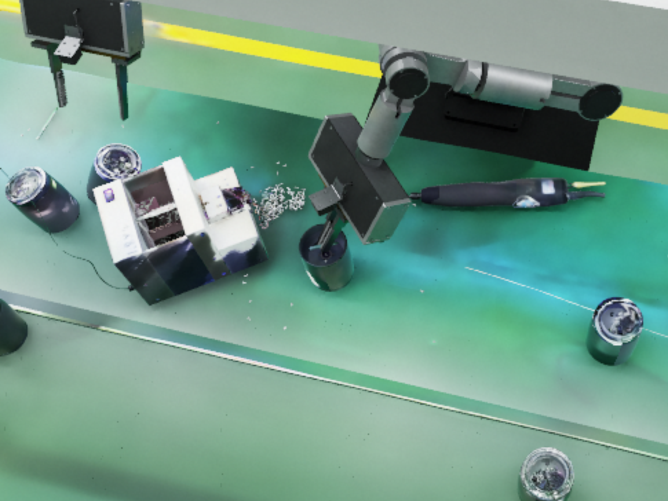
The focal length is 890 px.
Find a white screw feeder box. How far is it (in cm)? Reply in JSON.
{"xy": [203, 216], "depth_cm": 124.3}
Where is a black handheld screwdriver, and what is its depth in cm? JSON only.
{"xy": [539, 194], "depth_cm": 134.6}
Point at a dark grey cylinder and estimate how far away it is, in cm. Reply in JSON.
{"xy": [537, 492], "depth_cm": 109.4}
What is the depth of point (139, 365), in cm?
128.9
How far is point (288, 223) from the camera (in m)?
1.380
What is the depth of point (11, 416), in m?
1.261
